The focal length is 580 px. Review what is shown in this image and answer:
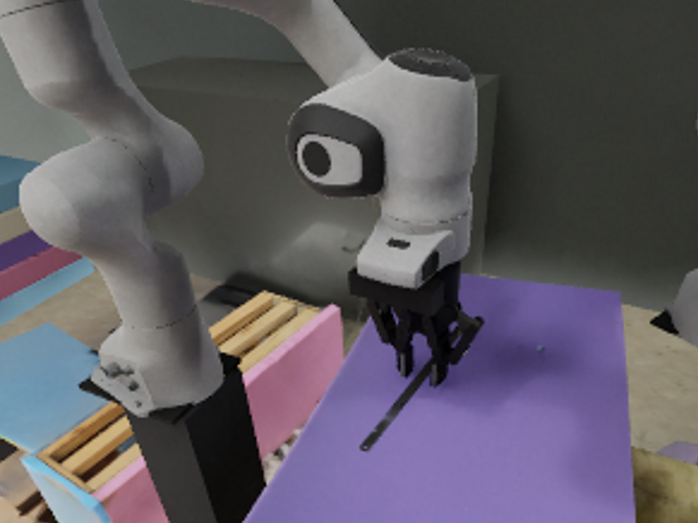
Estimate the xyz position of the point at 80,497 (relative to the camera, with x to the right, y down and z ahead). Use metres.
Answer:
(-0.598, 0.533, 1.211)

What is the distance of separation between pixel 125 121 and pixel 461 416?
1.736 feet

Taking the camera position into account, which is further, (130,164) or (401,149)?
(130,164)

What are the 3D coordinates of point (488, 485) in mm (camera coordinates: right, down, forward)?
(134, 219, 524)

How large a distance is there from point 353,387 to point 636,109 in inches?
71.00

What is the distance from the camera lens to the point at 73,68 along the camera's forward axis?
0.67 meters

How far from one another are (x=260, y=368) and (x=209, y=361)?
70.6cm

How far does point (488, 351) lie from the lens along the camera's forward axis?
0.72m

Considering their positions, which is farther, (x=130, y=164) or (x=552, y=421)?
(x=130, y=164)

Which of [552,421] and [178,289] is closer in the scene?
[552,421]

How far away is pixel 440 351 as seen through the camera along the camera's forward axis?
2.069 feet

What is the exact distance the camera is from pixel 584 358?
70.0 cm

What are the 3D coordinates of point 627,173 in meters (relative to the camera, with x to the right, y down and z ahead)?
(1.000, -0.287, 2.144)

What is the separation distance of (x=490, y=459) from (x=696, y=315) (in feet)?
1.86

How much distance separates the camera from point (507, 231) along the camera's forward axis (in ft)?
8.13

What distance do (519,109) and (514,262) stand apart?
0.63 m

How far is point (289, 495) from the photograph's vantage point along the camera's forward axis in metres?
0.53

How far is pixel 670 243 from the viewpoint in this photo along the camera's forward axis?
7.072 ft

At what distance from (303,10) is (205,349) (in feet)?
1.61

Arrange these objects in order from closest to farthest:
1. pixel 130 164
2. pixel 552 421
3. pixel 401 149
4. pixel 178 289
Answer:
1. pixel 401 149
2. pixel 552 421
3. pixel 130 164
4. pixel 178 289

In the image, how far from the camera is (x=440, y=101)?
49.5 cm

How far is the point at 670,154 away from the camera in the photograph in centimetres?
204.9

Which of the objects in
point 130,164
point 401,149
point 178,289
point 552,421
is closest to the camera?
point 401,149
